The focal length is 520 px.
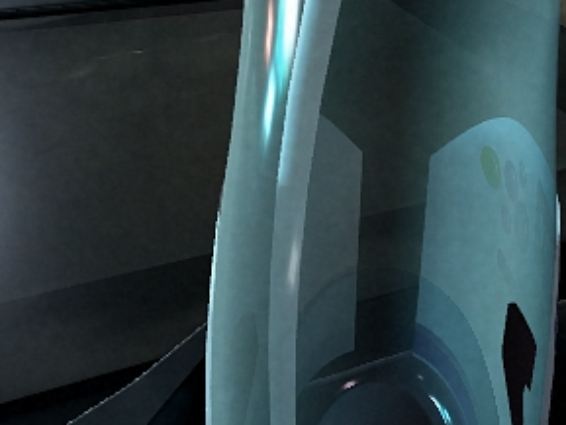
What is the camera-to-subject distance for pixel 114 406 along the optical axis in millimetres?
75

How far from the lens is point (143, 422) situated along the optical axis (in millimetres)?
71

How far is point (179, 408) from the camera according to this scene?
78mm

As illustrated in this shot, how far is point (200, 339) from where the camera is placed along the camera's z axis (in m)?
0.092

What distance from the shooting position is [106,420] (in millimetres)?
72
